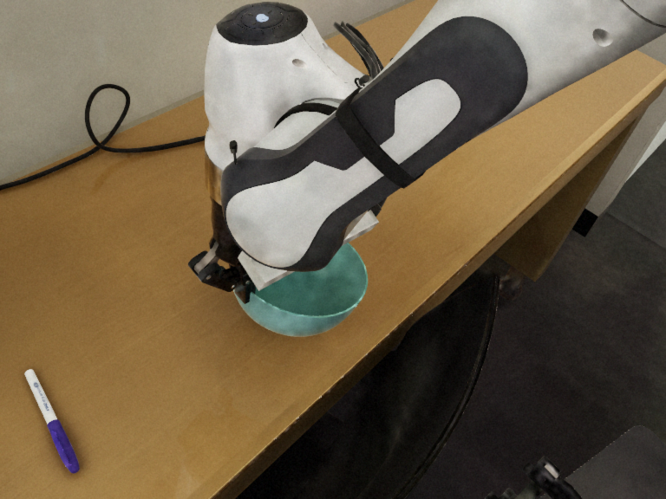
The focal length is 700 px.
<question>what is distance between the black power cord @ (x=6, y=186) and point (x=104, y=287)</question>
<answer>About 22 cm</answer>
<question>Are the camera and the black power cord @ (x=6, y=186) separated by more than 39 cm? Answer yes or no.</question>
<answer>Yes</answer>
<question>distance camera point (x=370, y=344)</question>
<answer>About 92 cm</answer>
